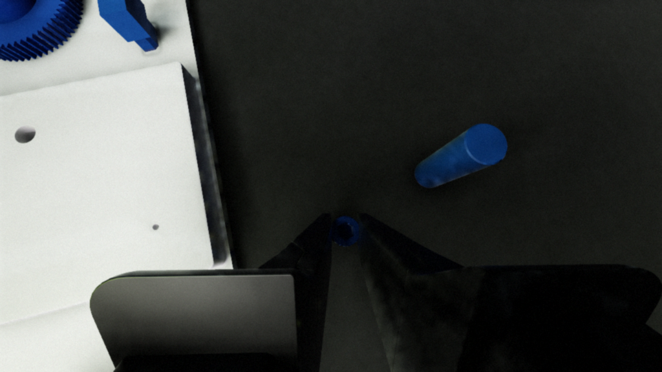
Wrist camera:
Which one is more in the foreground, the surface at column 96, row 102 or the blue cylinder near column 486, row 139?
blue cylinder near column 486, row 139
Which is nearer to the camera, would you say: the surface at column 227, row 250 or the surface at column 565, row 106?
surface at column 227, row 250
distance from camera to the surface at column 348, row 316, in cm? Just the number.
12.0
